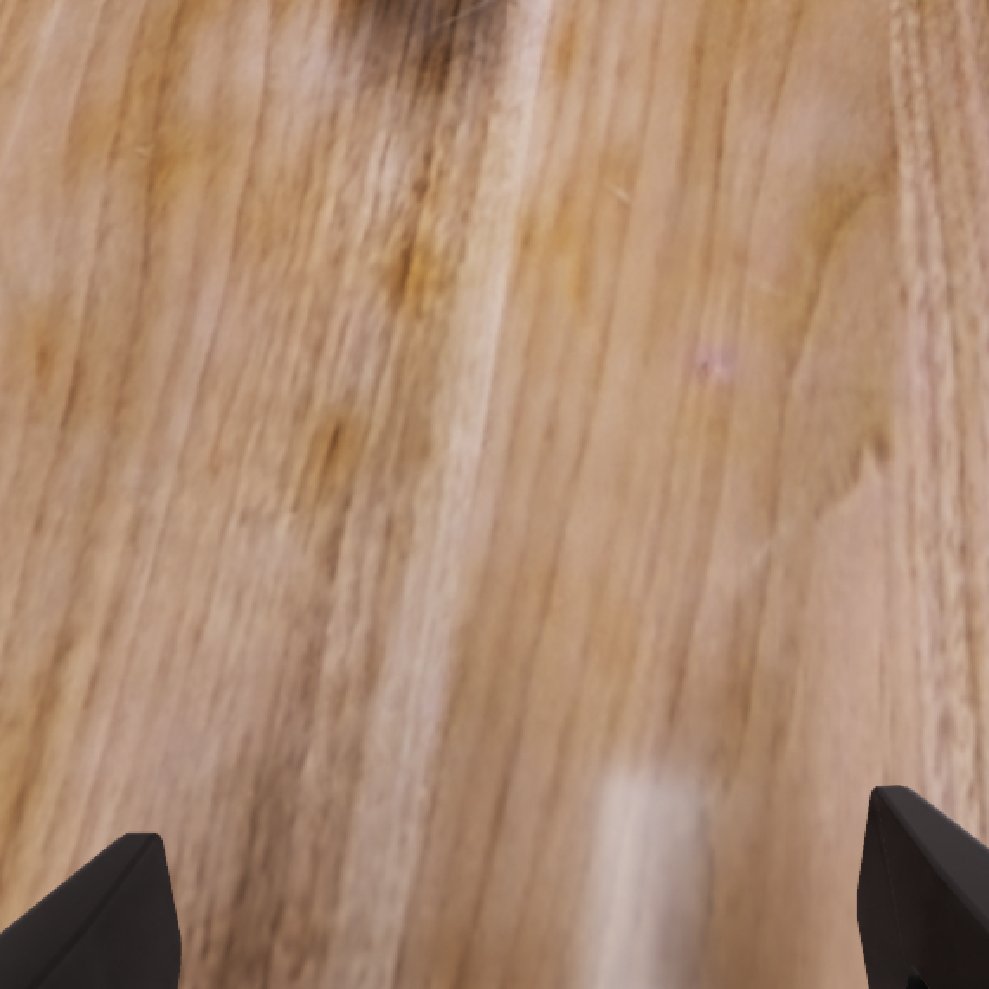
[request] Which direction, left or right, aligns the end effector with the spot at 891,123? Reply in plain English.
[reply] For the spot at 891,123, it's right.
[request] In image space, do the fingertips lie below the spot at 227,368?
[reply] Yes.
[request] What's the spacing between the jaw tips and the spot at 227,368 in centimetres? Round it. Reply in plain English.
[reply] That's about 17 centimetres.
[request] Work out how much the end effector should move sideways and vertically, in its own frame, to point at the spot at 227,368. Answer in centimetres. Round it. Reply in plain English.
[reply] Move 6 centimetres left and 2 centimetres down.
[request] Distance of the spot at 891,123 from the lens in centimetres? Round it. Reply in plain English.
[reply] 30 centimetres.
